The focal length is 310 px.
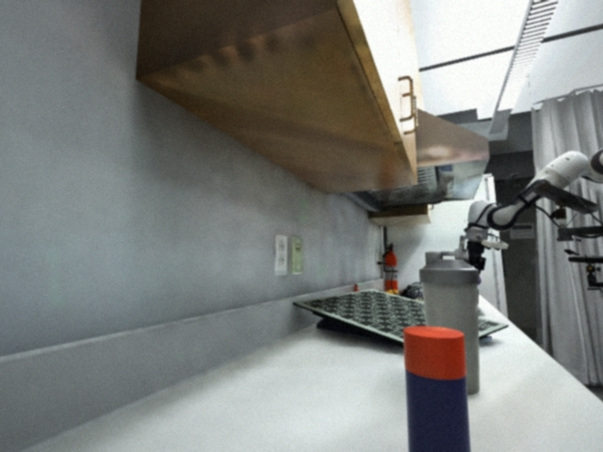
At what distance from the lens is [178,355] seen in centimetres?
52.2

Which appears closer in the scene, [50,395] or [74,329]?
[50,395]

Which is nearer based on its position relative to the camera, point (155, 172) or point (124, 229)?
point (124, 229)

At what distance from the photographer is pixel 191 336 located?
0.550m

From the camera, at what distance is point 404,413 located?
415 mm

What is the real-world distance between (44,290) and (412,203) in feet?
5.881

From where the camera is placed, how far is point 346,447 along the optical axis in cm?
33.8

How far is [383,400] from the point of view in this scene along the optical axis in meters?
0.456

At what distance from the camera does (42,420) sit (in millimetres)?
346

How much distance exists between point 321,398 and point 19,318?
392 millimetres

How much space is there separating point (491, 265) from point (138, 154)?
229.3 centimetres

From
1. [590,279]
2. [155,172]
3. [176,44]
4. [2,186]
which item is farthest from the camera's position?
[590,279]

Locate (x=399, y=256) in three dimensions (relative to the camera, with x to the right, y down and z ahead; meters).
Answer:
(0.745, 0.234, 2.384)

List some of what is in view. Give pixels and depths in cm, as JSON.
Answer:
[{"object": "cylindrical canister", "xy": [437, 424], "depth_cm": 26.0}, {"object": "door", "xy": [379, 45], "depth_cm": 50.5}, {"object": "flat rectangular board", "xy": [367, 312], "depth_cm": 86.5}]

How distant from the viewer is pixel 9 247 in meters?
0.343

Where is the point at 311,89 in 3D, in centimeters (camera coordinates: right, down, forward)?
(1.7, -22.9, 52.6)

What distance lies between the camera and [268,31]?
0.396 metres

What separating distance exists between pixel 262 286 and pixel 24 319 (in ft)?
1.645
